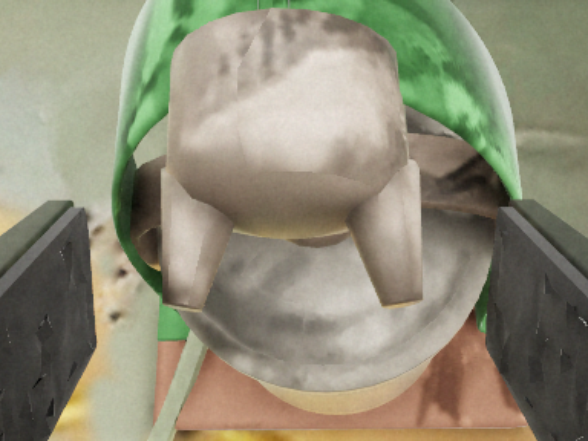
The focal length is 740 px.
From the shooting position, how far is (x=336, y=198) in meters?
0.104

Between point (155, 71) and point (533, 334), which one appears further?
point (155, 71)

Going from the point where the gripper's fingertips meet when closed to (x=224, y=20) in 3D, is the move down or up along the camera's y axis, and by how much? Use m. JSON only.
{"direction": "up", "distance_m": 0.037}

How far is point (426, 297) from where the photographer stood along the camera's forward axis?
199mm

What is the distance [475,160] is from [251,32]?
0.104m

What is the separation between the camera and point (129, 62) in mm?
141

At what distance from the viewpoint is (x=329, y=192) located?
102 millimetres

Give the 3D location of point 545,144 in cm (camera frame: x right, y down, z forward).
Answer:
(12.1, -3.6, 35.4)

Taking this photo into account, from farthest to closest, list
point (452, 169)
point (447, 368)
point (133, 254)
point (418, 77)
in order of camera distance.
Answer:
point (447, 368)
point (133, 254)
point (452, 169)
point (418, 77)

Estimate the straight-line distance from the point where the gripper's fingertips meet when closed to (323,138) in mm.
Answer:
27

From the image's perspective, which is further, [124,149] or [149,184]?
[149,184]

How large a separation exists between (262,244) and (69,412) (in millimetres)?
183

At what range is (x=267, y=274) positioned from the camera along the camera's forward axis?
19.7 centimetres

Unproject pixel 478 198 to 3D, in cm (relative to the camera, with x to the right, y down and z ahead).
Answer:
(4.7, -0.6, 18.7)

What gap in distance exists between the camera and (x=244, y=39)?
10.1 cm

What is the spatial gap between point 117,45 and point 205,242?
31.5 centimetres

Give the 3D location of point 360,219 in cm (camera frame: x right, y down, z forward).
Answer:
(1.0, 0.0, 10.7)

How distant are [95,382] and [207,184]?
0.259 meters

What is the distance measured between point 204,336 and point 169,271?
0.104 meters

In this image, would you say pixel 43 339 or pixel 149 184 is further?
pixel 149 184

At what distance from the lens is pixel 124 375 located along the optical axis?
1.104ft

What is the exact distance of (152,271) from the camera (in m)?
0.237

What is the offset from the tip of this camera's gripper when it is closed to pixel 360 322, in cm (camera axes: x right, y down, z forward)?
(1.8, 1.8, 8.0)

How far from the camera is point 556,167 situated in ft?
1.148

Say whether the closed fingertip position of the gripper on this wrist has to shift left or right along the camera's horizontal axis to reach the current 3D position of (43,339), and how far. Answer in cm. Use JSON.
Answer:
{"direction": "left", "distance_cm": 3.1}

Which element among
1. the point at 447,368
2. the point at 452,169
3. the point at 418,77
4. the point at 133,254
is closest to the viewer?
the point at 418,77

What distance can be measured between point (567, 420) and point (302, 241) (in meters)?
0.112
